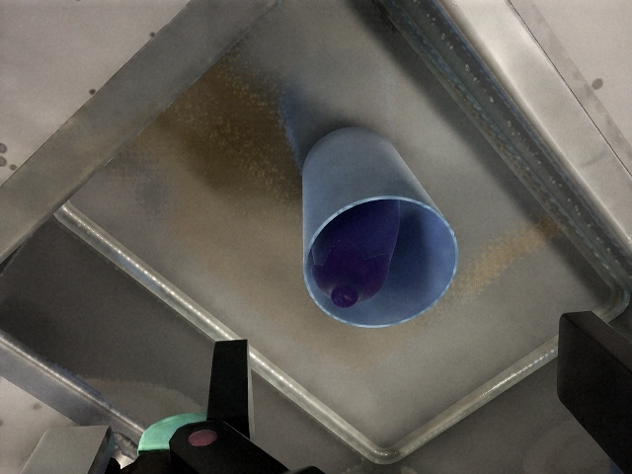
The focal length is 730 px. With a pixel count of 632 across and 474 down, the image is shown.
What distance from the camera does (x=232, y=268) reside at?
302 millimetres

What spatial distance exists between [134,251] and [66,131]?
0.106 m

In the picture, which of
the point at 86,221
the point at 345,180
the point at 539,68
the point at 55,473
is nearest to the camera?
the point at 55,473

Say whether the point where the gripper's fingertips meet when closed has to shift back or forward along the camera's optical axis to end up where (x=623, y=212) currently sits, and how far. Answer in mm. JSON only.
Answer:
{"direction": "forward", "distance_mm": 51}

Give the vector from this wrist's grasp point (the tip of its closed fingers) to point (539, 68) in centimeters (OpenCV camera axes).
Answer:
(4.0, -7.0, 2.5)

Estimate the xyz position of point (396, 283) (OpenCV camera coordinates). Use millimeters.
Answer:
(28, 16, 253)

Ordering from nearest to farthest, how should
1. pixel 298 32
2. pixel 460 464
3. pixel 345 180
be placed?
pixel 345 180 < pixel 298 32 < pixel 460 464

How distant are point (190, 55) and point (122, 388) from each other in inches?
4.82

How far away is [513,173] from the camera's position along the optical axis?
0.957 feet

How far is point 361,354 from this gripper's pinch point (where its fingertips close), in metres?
0.163

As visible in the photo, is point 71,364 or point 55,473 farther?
point 71,364

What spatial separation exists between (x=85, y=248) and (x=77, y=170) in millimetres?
89

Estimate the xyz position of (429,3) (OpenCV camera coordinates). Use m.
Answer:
(0.029, -0.060, 0.188)

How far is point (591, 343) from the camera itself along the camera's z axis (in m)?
0.149

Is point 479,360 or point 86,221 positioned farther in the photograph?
point 479,360

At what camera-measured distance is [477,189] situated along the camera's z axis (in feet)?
0.965

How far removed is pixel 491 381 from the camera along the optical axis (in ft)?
1.144

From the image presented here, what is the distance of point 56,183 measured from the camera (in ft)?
0.651

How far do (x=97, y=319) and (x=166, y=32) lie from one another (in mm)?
120

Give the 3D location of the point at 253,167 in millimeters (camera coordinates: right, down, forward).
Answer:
(-24, -26, 279)

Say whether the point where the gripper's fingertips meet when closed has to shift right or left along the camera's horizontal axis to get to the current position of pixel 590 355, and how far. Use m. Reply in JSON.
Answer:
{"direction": "right", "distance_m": 0.036}

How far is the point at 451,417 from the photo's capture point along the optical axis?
35.6 cm

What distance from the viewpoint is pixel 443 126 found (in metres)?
0.278

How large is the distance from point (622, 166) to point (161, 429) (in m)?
0.155

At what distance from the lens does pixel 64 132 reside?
193 millimetres

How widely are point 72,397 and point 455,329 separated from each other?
6.68 inches
